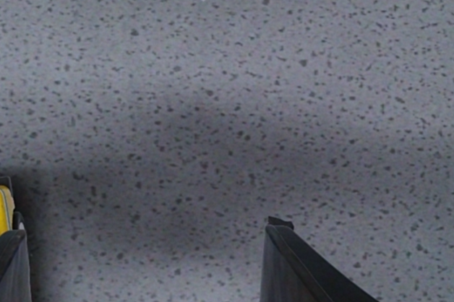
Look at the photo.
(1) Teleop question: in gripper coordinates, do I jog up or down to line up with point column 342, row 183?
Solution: Move down.
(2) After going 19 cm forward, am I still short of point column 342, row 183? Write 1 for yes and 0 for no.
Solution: 0
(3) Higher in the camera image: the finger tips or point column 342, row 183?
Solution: Point column 342, row 183 is higher in the camera image.
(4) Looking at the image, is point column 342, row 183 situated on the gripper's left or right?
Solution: Going by the photo, right.
